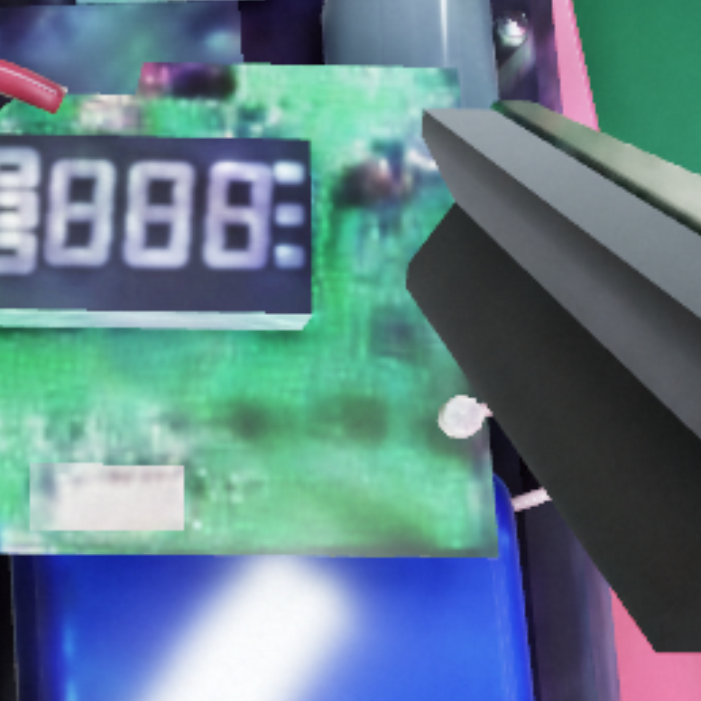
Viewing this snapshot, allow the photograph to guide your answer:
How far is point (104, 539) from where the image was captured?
14.7 cm

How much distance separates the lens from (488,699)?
16.2 cm

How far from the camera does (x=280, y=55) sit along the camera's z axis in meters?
0.205

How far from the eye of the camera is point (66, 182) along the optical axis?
0.145m

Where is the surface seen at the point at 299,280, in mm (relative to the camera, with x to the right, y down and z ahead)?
(-7, -9, 148)

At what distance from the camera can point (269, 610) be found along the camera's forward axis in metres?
0.158

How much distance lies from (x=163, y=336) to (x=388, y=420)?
0.106 feet

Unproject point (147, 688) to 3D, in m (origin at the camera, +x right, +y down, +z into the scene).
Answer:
(-0.028, 0.046, 0.153)

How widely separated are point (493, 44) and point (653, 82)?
51 millimetres

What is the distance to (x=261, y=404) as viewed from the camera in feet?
0.508

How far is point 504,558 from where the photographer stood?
16.5cm

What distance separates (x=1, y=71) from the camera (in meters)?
0.152

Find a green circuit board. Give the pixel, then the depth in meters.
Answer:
(161, 382), 0.153 meters
